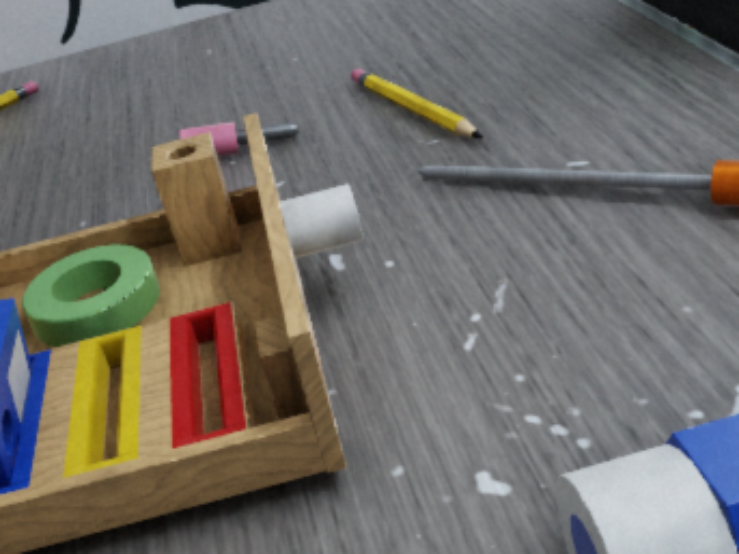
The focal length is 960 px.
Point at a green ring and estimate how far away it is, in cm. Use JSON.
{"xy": [87, 322], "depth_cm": 34.4}
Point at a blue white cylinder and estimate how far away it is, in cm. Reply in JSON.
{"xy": [668, 546], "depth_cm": 19.9}
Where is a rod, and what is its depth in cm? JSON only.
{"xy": [729, 188], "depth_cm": 35.1}
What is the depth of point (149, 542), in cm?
27.9
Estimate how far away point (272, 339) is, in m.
0.280
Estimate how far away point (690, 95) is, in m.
0.444
